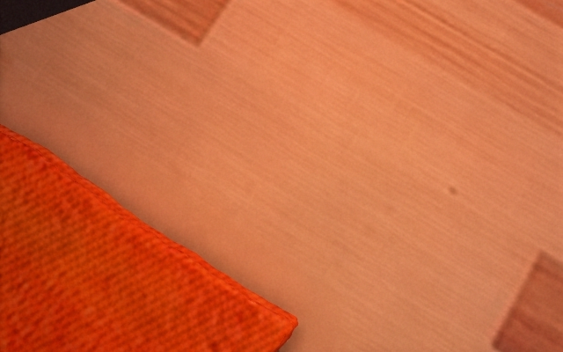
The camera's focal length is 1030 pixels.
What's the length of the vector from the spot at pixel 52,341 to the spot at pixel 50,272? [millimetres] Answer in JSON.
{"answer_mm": 18}
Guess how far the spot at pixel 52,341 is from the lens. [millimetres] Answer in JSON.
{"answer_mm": 256}
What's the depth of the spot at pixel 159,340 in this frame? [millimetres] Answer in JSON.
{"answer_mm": 259}
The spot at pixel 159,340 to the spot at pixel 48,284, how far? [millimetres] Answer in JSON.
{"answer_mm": 32}
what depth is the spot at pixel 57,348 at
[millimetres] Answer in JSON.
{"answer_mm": 256}
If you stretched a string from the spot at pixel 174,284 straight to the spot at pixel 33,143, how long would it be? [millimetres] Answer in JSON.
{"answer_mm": 57}
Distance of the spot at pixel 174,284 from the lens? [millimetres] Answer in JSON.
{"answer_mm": 262}
